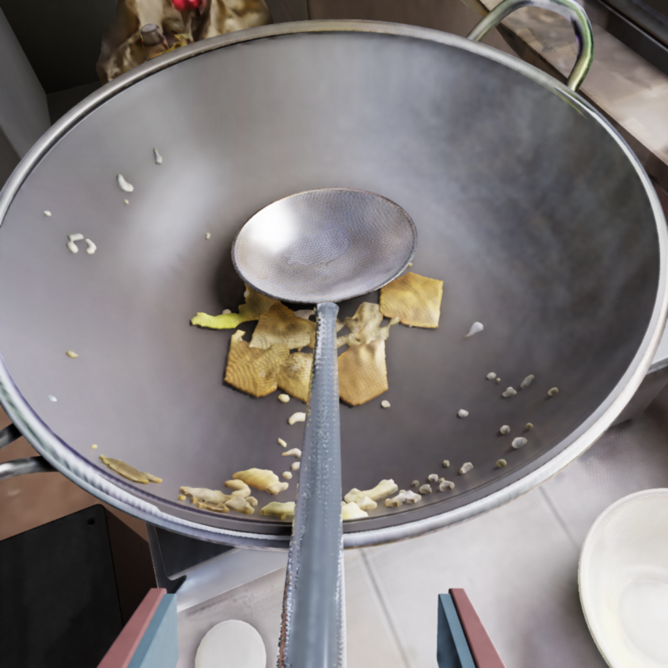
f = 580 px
<question>How far off are the gripper fingertips from the long steel ladle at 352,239?</question>
<answer>29.9cm.</answer>
<question>Which way should you move, and how far in each direction, so you point directly at the point at 613,136?</question>
<answer>Right 16.4cm, up 16.6cm.</answer>
<question>Which way and how far, horizontally and vertically, to line the fingers up with the point at 265,99?</question>
<answer>Left 4.4cm, up 21.4cm.</answer>
<question>the move, not forward, that aims the claw at the point at 597,423?</question>
<answer>Right 11.3cm, up 3.2cm.</answer>
